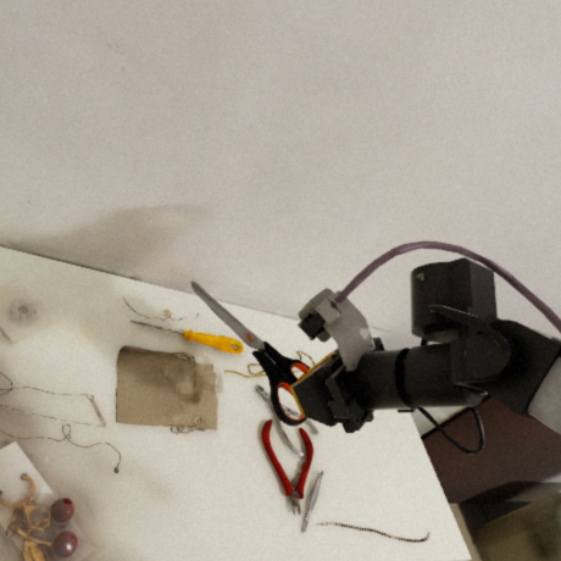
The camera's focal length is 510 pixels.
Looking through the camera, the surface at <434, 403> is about 45.1 centimetres away.
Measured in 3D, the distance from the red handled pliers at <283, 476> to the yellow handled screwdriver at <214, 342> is 19.3 centimetres.
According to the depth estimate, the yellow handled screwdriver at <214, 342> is 68.0 centimetres from the camera.
